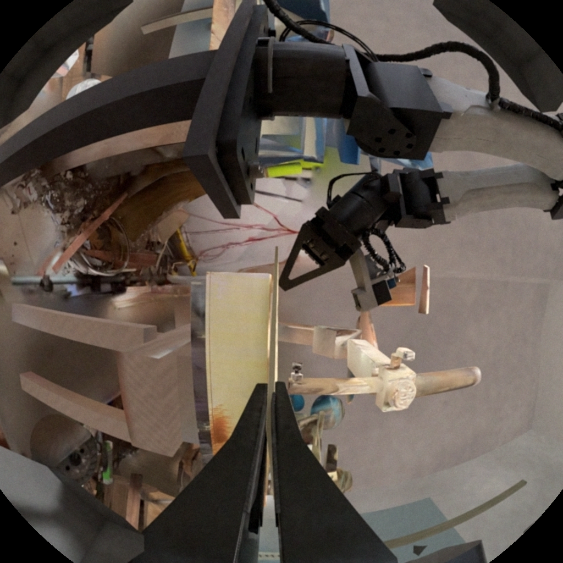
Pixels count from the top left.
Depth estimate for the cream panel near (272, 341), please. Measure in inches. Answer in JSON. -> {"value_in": 4.2}
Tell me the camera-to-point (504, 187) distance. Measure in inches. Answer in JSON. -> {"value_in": 7.6}
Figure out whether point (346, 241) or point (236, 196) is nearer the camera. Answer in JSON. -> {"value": "point (236, 196)"}
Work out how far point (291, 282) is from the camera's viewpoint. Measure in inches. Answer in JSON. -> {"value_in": 11.4}
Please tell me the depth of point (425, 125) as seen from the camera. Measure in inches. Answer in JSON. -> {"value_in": 5.1}
